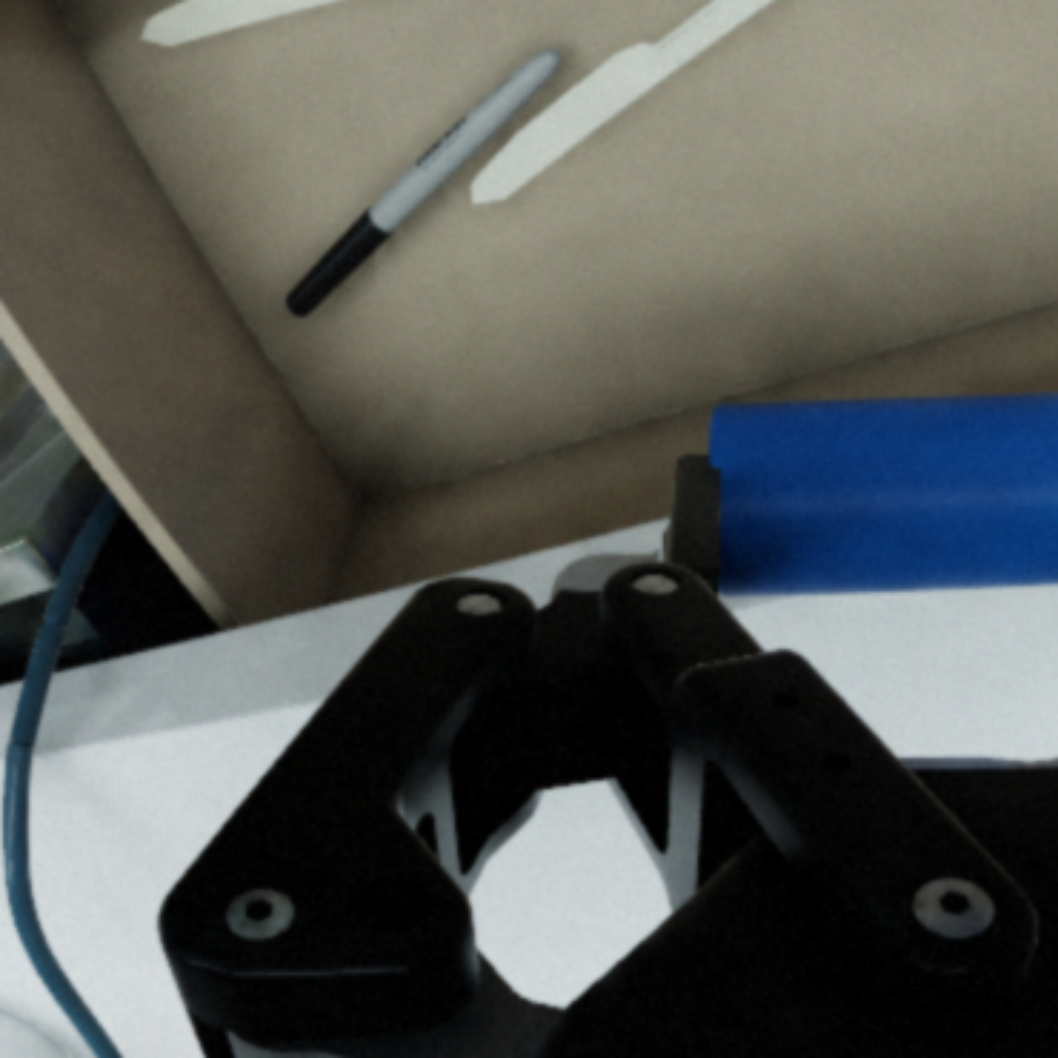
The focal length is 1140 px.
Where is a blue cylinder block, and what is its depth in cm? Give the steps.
Pixel: (990, 516)
Edge pixels: (912, 398), (919, 591)
Apparent size = sqrt((919 - 912)^2 + (591 - 398)^2) = 193 px
True size: about 2.8 cm
Depth = focal length * true size / apparent size = 1140 * 2.8 / 193 = 16.5 cm
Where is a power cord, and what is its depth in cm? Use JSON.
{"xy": [32, 690], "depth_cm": 29.3}
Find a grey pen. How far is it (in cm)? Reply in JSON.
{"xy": [490, 112], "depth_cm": 34.4}
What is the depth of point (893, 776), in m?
0.086
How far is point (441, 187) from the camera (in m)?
0.372
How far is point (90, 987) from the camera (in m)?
0.402
